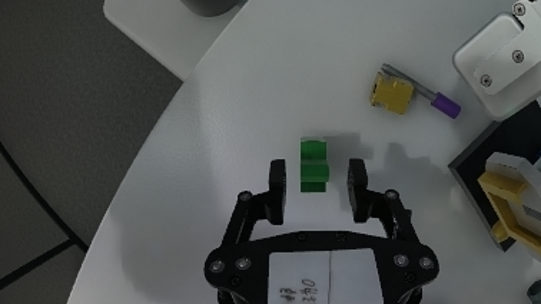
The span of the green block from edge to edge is 1.6cm.
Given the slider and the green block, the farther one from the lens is the slider.
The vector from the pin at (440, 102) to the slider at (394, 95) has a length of 4.4cm.
